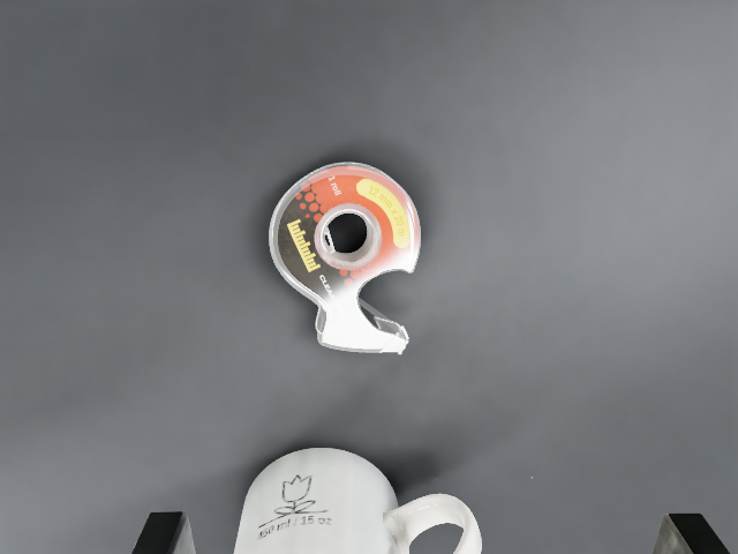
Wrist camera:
How do point (107, 487) and point (106, 51) compare, which is closer to the camera? Answer: point (106, 51)
Depth check: is point (230, 425) in front of point (476, 43) from the camera's point of view? (Y/N) Answer: N
So how far is point (445, 398) from point (106, 51) (m)? Answer: 0.229 metres
Quick one: depth of point (436, 438) (m)? Answer: 0.292 metres
Range to point (445, 398) (m)? Answer: 0.286 metres
Is point (208, 367) more distant from the camera than 0.13 metres? (Y/N) Answer: Y
